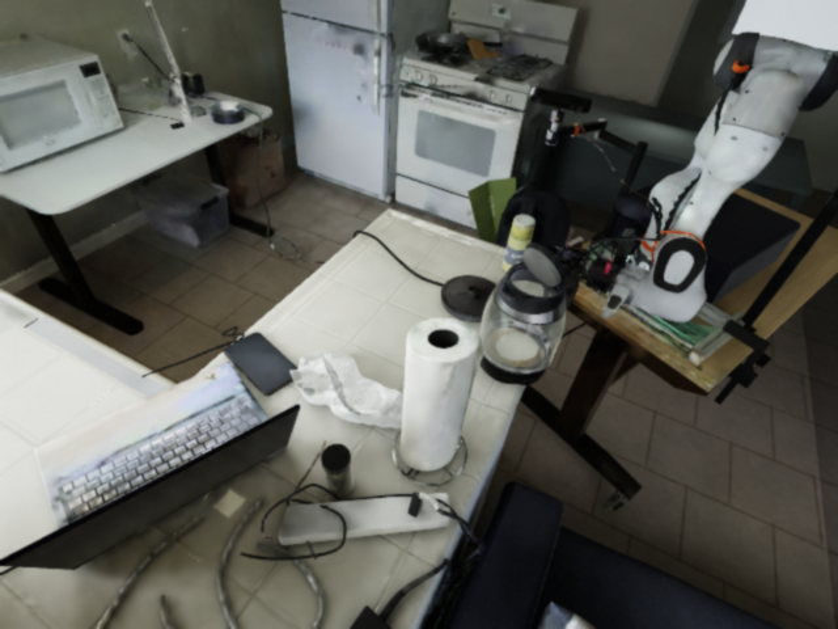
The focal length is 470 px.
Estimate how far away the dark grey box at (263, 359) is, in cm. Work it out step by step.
True size ≈ 8.6 cm
Edges: (246, 377), (276, 347)
Apparent size = √((276 - 246)² + (377 - 347)²) = 42 px
Distance from the camera = focal length · true size / apparent size = 470 · 8.6 / 42 = 96.2 cm
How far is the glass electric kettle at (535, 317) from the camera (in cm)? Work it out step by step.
True size ≈ 14.9 cm
Edges: (487, 302), (564, 327)
Apparent size = √((564 - 487)² + (327 - 302)²) = 81 px
Distance from the camera = focal length · true size / apparent size = 470 · 14.9 / 81 = 86.5 cm
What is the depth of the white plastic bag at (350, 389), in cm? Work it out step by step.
True size ≈ 9.3 cm
Edges: (337, 416), (359, 372)
Apparent size = √((359 - 337)² + (416 - 372)²) = 49 px
Distance from the camera = focal length · true size / apparent size = 470 · 9.3 / 49 = 89.2 cm
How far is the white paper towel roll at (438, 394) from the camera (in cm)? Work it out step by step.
True size ≈ 9.9 cm
Edges: (403, 392), (470, 396)
Apparent size = √((470 - 403)² + (396 - 392)²) = 67 px
Distance from the camera = focal length · true size / apparent size = 470 · 9.9 / 67 = 69.4 cm
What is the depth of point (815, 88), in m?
0.877
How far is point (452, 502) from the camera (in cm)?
76.1
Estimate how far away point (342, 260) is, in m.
1.210
